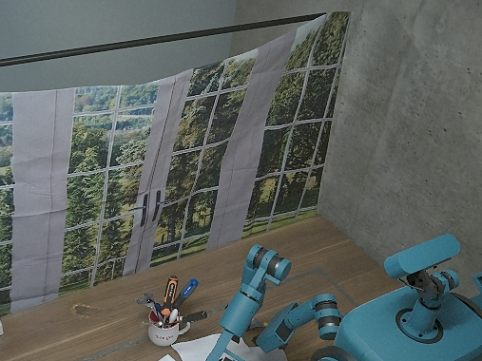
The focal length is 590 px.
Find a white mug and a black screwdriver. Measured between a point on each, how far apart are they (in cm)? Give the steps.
White mug: pixel (162, 337), depth: about 177.0 cm
Black screwdriver: pixel (195, 315), depth: about 169.7 cm
Gap in the image plane: about 12.8 cm
Depth gap = 177.0 - 169.7 = 7.3 cm
Straight-line distance = sqrt(gap in the image plane^2 + depth gap^2) = sqrt(12.8^2 + 7.3^2) = 14.7 cm
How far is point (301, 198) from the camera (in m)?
2.286
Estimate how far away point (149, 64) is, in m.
2.538
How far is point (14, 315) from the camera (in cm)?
186.2
